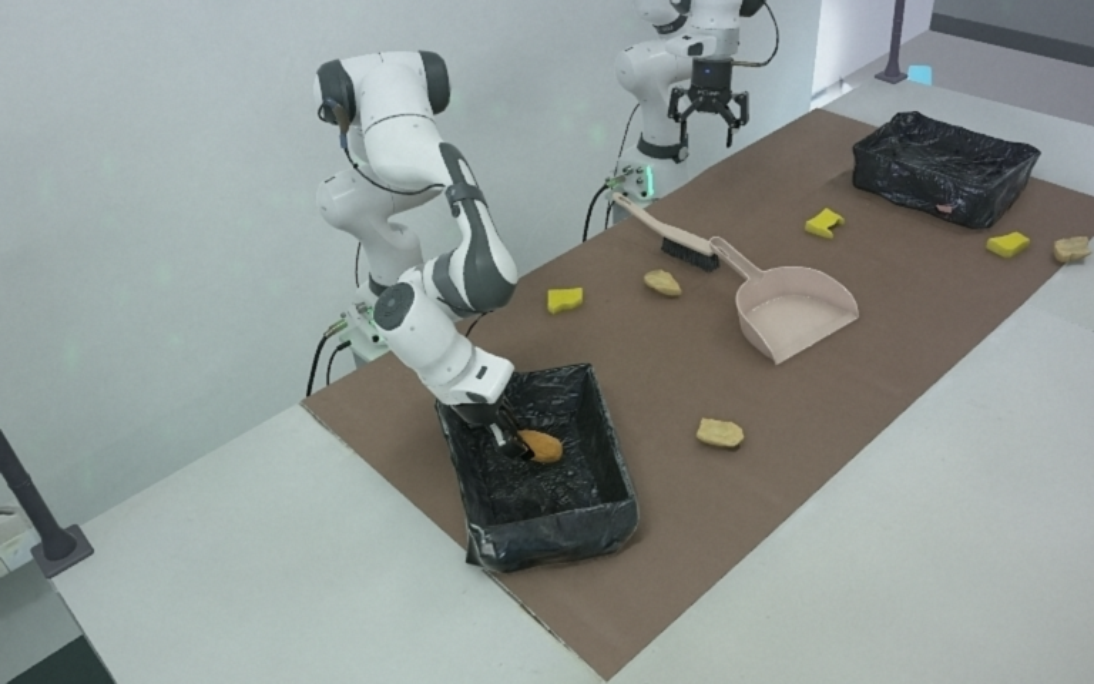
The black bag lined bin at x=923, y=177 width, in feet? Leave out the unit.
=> 1.2
